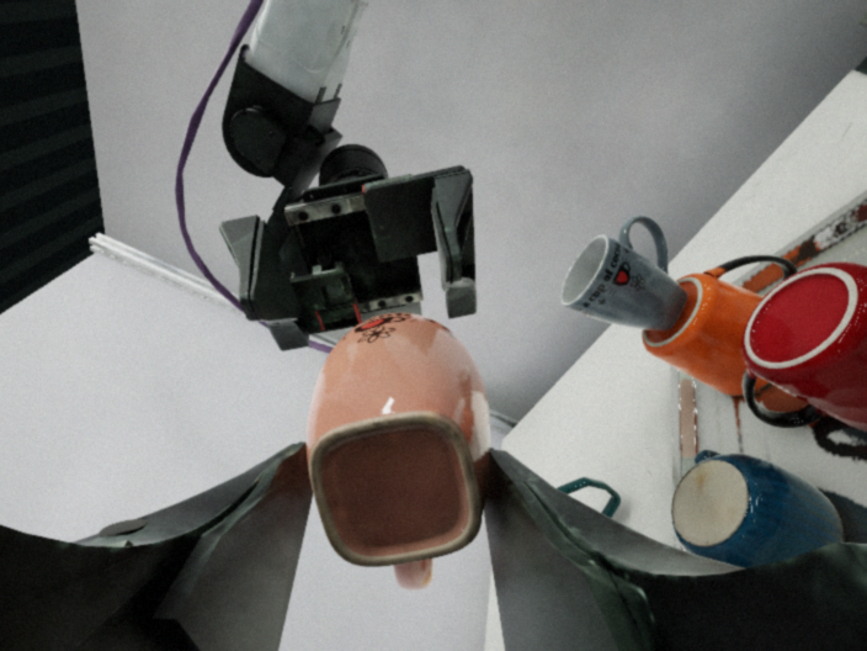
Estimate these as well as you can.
Measure the sideways offset of the dark green mug near 581,481 from the jaws. A rough figure will do.
Answer:
right: 8 inches
what sideways move puts the gripper in line with the blue grey mug near 648,305? A rough figure will do.
Answer:
right: 8 inches
Looking at the image, does the red mug near 818,370 sit to the right of the end effector? Answer yes or no.
Answer:
yes
